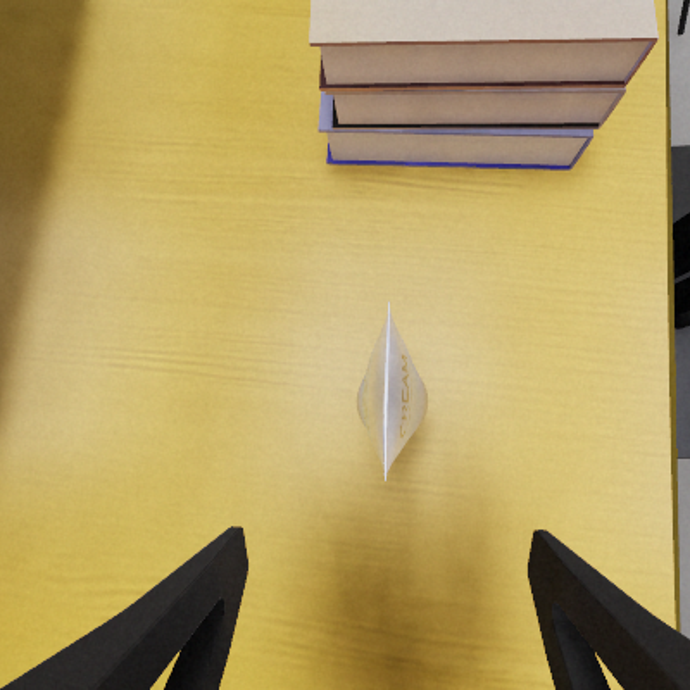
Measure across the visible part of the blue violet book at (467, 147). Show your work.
True size ≈ 16.9 cm
Endpoints: (319, 127), (576, 163)
Size in pixels = √((576 − 319)² + (163 − 127)²) = 260 px
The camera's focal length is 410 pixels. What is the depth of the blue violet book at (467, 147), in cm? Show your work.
Distance from the camera = focal length × true size / size in pixels = 410 × 16.9 / 260 = 26.6 cm
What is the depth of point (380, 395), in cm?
13.3
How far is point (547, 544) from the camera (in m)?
0.090
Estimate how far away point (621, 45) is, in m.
0.196
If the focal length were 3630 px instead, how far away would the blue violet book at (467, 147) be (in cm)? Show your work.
Distance from the camera = focal length × true size / size in pixels = 3630 × 16.9 / 260 = 235.9 cm
